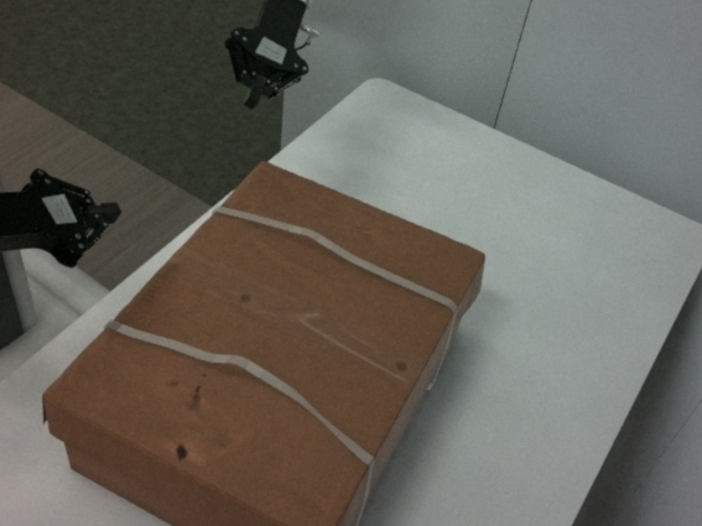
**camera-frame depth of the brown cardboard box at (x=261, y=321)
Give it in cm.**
83.7 cm

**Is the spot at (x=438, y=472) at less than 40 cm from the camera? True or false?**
False

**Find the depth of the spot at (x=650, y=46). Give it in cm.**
116.1 cm

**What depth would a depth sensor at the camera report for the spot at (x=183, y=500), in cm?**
74.7 cm

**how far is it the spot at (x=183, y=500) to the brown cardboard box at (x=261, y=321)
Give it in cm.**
18.8 cm

